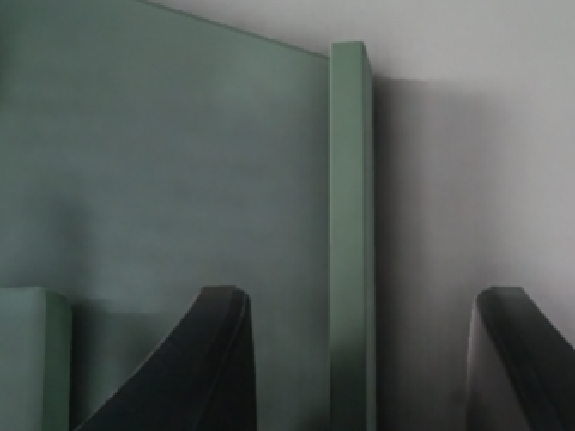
**Question:** how far do I still have to push forward to be even with the surface at 366,21
Don't use digits.
**Answer:** Five centimetres

**Question:** Do I correct left or right to get aligned with the surface at 526,198?
**Answer:** Right

**Question:** Please check if the fingers are aligned to the surface at 366,21 within 1 centimetre. True or false?
**Answer:** False

**Question:** How far is the surface at 526,198 displaced vertically from the end effector's aim, in the end effector frame? Don't use digits.
**Answer:** One centimetre up

